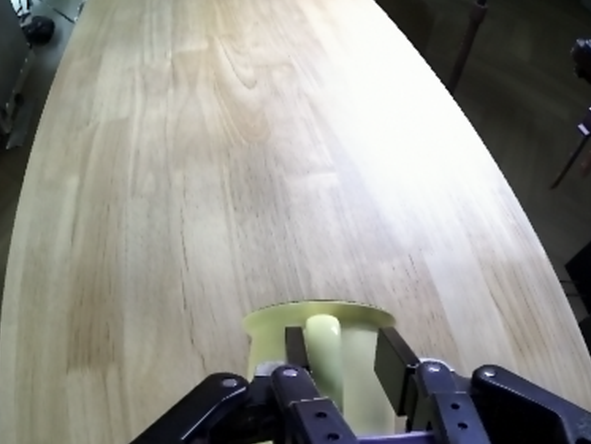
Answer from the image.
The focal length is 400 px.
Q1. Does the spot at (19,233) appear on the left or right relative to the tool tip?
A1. left

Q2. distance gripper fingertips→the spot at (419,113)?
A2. 36.1 cm

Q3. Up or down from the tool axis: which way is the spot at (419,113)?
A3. up

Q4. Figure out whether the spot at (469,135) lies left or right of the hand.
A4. right

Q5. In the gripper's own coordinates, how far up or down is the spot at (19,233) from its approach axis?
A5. 2.4 cm up

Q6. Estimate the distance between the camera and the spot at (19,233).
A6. 33.4 cm

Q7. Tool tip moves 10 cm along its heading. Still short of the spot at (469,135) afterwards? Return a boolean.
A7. true

